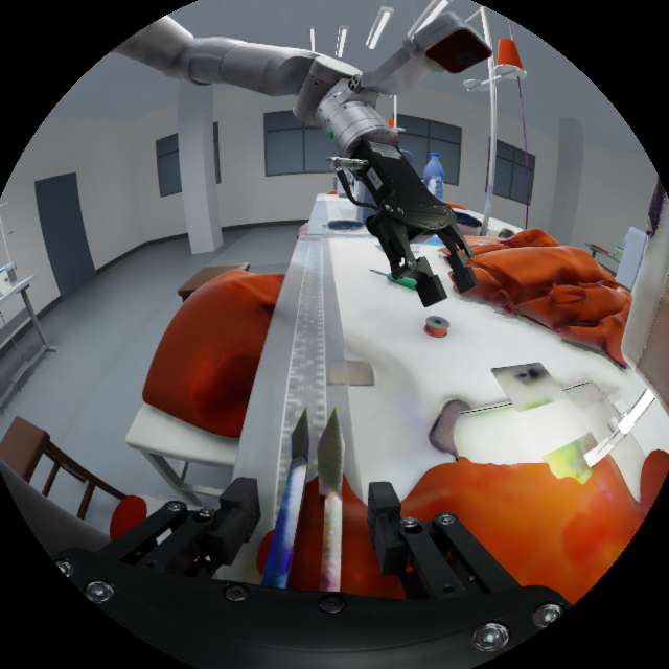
Projected onto the approach axis, the distance from the fingertips to the orange cloth at column 615, row 313 comes to 95 millimeters.
Projected onto the approach axis, the distance from the fingertips to the sewing machine slide plate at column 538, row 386 comes to 67 millimeters.
Taken left-right from the claw, the sewing machine slide plate is located 164 millimeters to the right.
From the hand camera's perspective, the orange cloth at column 615, row 313 is offset from the gripper centerline by 101 millimeters up.
Measured from the fingertips, pixel column 287, row 349 is 124 millimeters away.
The camera's distance to pixel column 348, row 475 comes out to 104 millimeters.
The gripper's remaining advance to be level with pixel column 237, row 423 is 352 millimeters.
Measured sideways from the fingers, the position of the orange cloth at column 615, row 313 is 386 millimeters to the right.
